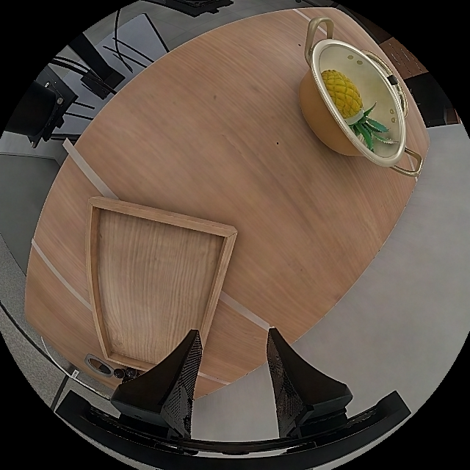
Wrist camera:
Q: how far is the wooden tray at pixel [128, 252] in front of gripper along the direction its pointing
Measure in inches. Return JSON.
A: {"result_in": 2.7}
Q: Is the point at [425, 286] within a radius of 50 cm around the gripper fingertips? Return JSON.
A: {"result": true}
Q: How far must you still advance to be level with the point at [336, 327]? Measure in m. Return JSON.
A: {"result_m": 0.097}
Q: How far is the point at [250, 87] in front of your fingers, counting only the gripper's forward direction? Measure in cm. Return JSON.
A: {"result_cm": 9.0}
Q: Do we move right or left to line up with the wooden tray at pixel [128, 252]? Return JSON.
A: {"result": "left"}
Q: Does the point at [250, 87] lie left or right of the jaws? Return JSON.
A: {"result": "right"}
